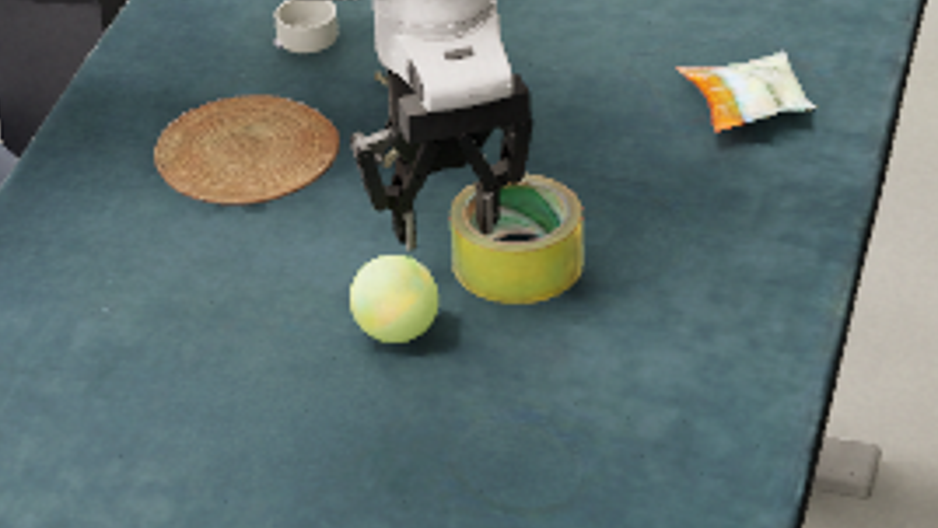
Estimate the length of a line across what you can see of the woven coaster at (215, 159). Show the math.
True span ~ 15.7 cm
Edges: (154, 163), (339, 137)
Span in pixels = sqrt((339 - 154)**2 + (163 - 137)**2) = 187 px
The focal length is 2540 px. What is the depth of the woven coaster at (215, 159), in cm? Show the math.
Distance = focal length * true span / span in pixels = 2540 * 15.7 / 187 = 213.3 cm
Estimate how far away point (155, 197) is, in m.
2.10
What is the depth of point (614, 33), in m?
2.23
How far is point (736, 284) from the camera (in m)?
1.92
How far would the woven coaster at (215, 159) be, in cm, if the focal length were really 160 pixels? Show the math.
Distance = focal length * true span / span in pixels = 160 * 15.7 / 187 = 13.4 cm
